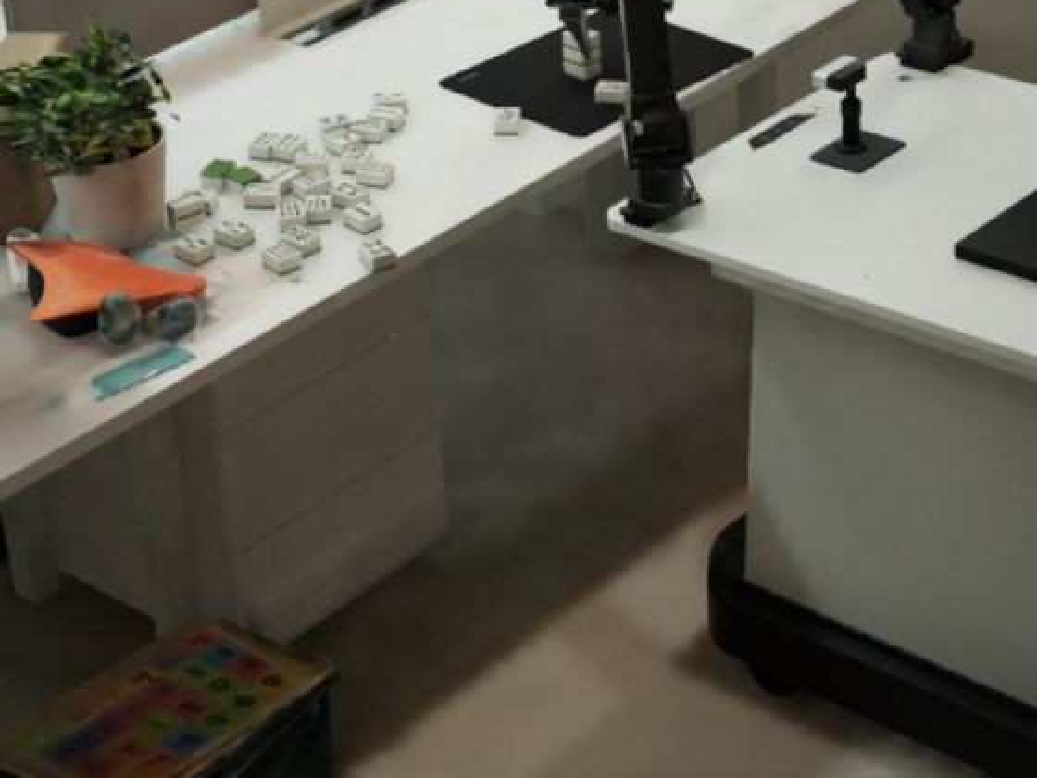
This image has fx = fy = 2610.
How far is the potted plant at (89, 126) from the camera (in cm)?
324.3
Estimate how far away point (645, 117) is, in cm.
323.3
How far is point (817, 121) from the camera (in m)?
3.546
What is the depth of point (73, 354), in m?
3.078
